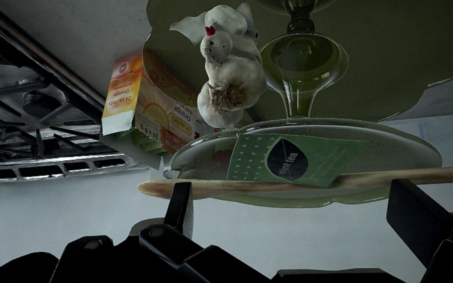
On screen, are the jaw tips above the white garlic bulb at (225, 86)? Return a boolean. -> False.
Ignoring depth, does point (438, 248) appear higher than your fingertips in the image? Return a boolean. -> False.
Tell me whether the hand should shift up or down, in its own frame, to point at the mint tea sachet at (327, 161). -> Shift down.
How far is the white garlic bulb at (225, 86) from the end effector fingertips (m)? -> 0.129 metres.
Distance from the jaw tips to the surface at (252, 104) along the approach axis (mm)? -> Roughly 150 millimetres.
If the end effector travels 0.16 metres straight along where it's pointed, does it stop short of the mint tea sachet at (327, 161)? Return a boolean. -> False
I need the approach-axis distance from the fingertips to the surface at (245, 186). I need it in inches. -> 4.7 inches in the pointing direction.
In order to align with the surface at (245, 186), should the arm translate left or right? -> Going by the photo, left.
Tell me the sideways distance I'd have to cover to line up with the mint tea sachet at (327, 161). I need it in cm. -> 4.3 centimetres to the right.
